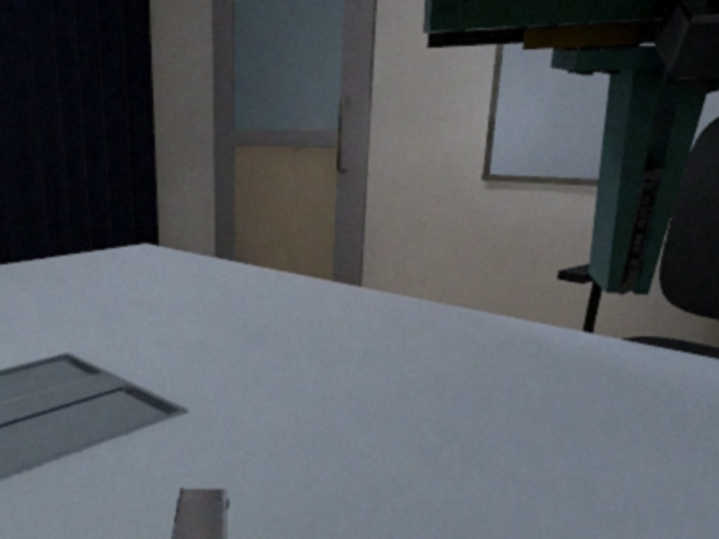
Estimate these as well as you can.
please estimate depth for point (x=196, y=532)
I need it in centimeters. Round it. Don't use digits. sixteen centimetres
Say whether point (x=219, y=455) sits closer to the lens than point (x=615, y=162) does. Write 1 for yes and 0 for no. 0
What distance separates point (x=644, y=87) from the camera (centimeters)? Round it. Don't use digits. twenty-four centimetres
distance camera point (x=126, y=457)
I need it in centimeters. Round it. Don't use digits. sixty-six centimetres
